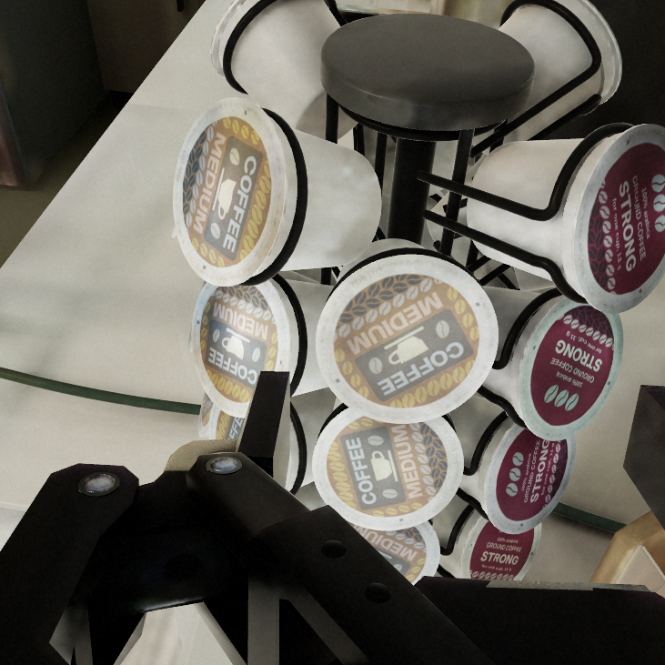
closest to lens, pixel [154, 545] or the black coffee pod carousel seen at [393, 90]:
pixel [154, 545]
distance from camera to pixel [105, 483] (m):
0.109
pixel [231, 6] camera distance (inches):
10.0
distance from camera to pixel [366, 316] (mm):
200
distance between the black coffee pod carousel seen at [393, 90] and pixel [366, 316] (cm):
6.4
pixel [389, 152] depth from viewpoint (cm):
28.4
